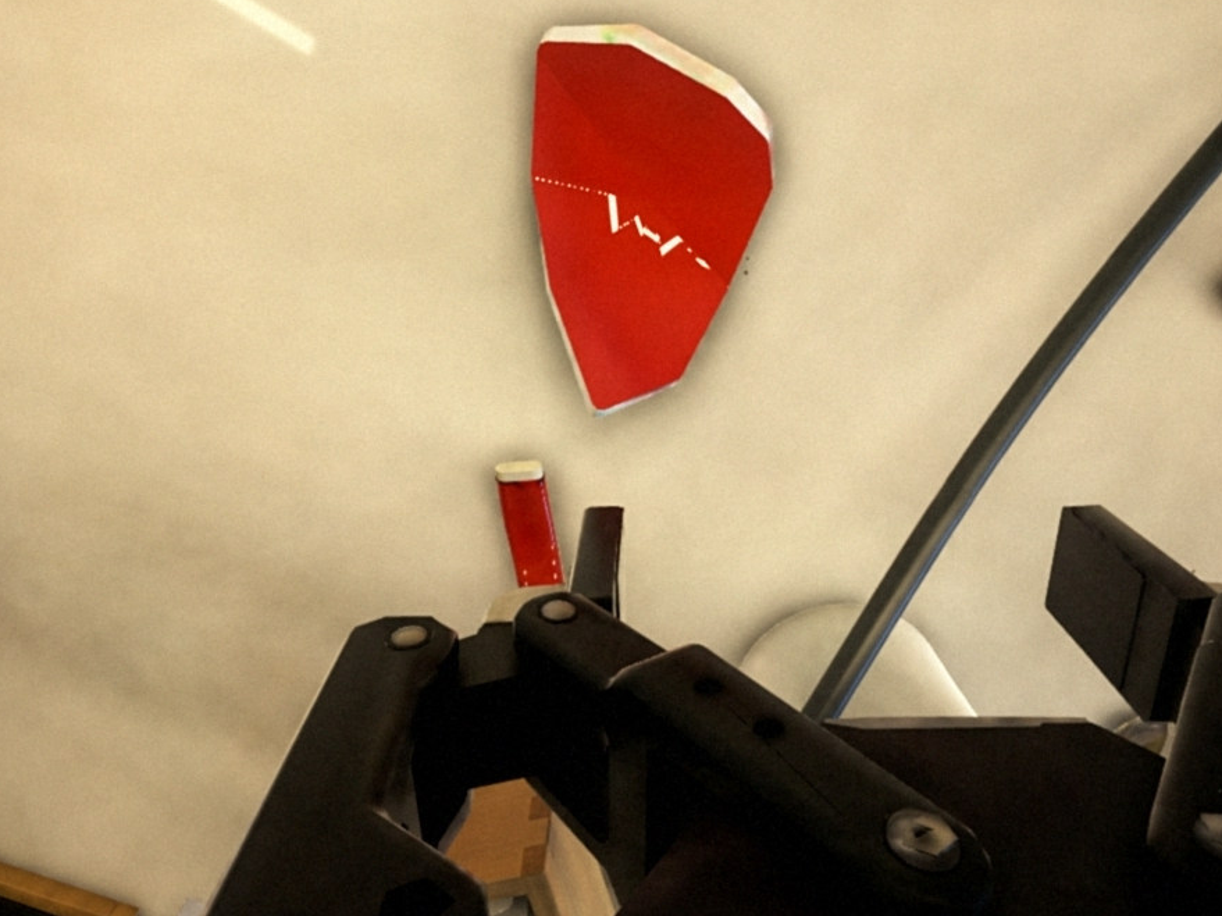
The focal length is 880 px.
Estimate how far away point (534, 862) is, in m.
0.28
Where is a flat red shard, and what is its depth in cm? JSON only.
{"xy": [686, 177], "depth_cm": 25.2}
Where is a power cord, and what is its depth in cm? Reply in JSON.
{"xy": [864, 651], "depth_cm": 20.6}
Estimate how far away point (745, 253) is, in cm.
26.6
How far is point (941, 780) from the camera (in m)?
0.09
